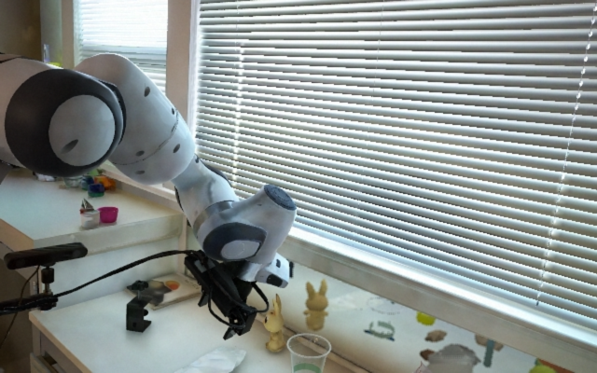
Pixel (x=131, y=119) has a depth from the camera of 55 cm.
As for the yellow bunny toy near (x=274, y=321) and pixel (x=35, y=353), the farther away is pixel (x=35, y=353).
Straight-line distance, the yellow bunny toy near (x=274, y=321) to the black clamp near (x=134, y=324): 38 cm.
